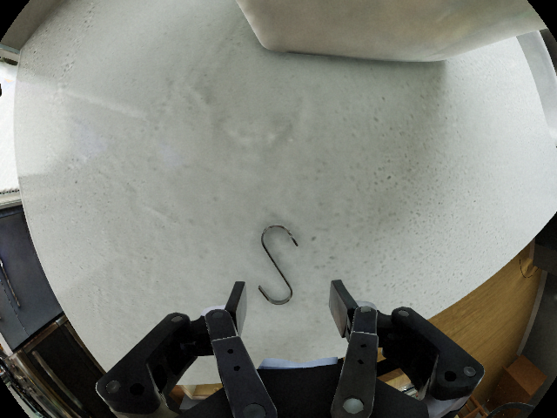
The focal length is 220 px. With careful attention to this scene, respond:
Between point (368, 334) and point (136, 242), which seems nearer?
point (368, 334)

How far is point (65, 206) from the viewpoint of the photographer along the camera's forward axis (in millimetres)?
174

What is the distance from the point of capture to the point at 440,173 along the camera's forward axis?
0.560ft

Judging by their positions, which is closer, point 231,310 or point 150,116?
point 231,310

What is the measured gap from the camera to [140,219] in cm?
17.7

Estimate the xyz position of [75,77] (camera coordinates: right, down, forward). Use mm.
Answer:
(-237, -154, 150)

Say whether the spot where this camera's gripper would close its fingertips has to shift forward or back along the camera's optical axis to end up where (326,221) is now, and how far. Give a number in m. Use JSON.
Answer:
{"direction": "forward", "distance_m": 0.033}

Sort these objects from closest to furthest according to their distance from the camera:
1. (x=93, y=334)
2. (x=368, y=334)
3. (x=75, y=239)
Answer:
(x=368, y=334) → (x=75, y=239) → (x=93, y=334)

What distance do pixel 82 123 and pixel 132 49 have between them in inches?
3.68

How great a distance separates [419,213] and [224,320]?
182 mm

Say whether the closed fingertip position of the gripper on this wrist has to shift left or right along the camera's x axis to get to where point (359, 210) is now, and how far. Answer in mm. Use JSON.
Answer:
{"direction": "right", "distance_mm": 60}

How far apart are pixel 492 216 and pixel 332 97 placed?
0.757 feet

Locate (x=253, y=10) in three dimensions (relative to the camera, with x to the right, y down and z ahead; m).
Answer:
(-0.015, -0.117, 0.095)

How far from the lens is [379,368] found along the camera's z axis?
47.7cm

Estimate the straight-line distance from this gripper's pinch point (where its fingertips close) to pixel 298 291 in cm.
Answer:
4.7

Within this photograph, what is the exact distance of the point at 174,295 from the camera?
18.9 centimetres

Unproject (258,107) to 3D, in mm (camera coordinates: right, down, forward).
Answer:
(-16, -79, 163)

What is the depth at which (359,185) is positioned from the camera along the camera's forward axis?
0.173 meters

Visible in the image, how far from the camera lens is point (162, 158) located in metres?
0.168

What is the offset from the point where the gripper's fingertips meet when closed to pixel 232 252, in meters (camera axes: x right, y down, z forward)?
(-0.045, -0.020, 0.037)

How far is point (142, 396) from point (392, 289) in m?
0.212

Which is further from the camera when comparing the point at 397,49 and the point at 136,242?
the point at 136,242

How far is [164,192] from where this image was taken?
0.173 m

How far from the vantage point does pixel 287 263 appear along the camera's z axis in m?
0.183

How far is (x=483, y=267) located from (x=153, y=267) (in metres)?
0.373

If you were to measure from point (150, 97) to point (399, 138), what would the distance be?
8.73 inches

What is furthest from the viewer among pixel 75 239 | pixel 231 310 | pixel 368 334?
pixel 75 239
